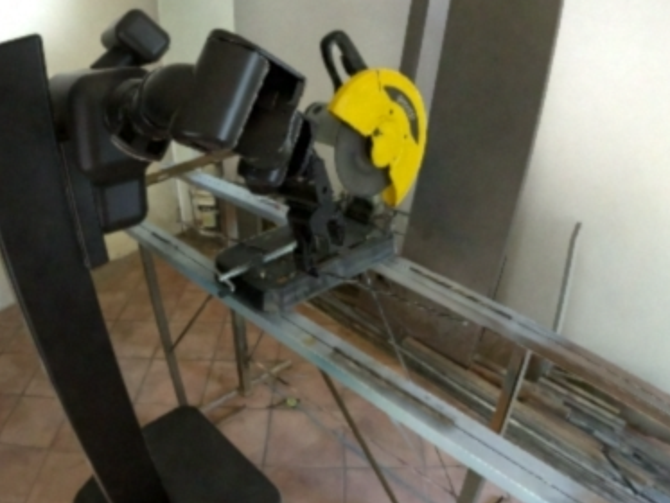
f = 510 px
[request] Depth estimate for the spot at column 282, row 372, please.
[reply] 2.25 m.
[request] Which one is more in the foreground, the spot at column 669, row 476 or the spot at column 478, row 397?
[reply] The spot at column 669, row 476.
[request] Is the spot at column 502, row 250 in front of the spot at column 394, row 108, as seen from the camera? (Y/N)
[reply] N.
